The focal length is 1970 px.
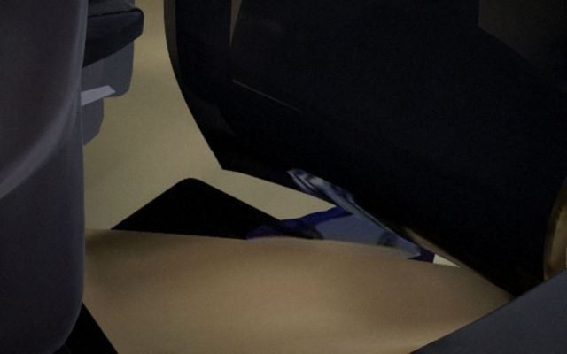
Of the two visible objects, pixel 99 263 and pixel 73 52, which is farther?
pixel 99 263

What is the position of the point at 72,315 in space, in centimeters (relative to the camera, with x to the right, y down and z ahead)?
(-12.1, 8.0, 112.9)

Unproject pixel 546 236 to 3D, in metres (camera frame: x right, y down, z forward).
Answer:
(0.203, 0.046, 1.521)

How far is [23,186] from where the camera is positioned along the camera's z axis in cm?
99.6

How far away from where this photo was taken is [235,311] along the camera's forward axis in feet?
5.177

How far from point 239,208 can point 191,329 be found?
0.295m

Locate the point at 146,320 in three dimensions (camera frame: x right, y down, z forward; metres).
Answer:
(-0.109, 0.114, 1.563)

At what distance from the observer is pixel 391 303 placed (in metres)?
1.599

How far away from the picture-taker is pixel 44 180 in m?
1.016

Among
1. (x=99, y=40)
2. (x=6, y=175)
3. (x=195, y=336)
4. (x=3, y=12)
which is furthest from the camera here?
(x=99, y=40)

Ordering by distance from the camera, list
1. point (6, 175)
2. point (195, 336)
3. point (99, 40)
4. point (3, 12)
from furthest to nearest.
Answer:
point (99, 40)
point (195, 336)
point (6, 175)
point (3, 12)

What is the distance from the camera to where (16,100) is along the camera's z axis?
32.62 inches

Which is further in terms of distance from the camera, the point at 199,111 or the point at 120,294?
the point at 199,111

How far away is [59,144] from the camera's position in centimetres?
100.8

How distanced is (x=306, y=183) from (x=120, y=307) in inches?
8.87

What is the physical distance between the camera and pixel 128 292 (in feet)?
5.314

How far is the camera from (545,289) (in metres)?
1.394

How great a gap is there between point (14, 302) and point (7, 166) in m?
0.232

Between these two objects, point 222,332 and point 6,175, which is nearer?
point 6,175

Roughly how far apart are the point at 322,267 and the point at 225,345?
0.615 feet

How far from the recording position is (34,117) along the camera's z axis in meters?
0.842

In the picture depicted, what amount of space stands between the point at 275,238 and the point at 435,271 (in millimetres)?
154

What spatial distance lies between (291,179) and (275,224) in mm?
45
